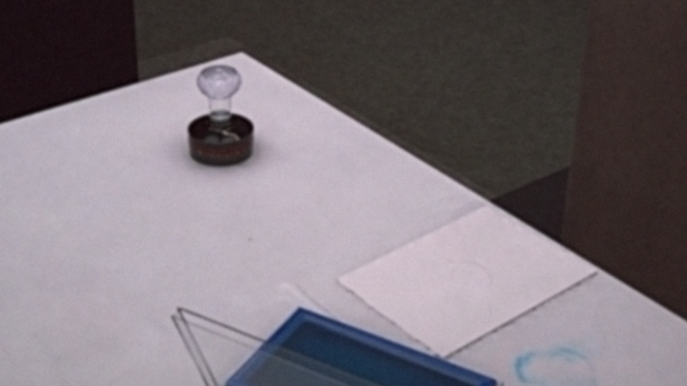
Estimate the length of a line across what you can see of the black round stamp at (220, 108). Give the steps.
Physical size ~ 7.0 cm
Opposite edges: (220, 65), (220, 154)
Size in the image = 154 - 65 = 89 px
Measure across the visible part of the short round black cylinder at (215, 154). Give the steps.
Physical size ~ 4.9 cm
Opposite edges: (190, 156), (252, 153)
Size in the image = sqrt((252 - 190)**2 + (156 - 153)**2) = 62 px
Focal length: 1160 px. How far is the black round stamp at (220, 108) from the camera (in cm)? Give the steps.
Distance = focal length * physical size / size in the image = 1160 * 7.0 / 89 = 91.2 cm
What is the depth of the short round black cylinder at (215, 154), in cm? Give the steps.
Distance = focal length * physical size / size in the image = 1160 * 4.9 / 62 = 91.7 cm
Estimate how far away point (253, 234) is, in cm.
82.3
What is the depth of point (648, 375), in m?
0.688
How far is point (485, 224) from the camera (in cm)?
83.3
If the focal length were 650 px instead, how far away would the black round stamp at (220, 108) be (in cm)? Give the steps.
Distance = focal length * physical size / size in the image = 650 * 7.0 / 89 = 51.1 cm
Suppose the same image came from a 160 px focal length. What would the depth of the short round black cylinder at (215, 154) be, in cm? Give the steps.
Distance = focal length * physical size / size in the image = 160 * 4.9 / 62 = 12.6 cm
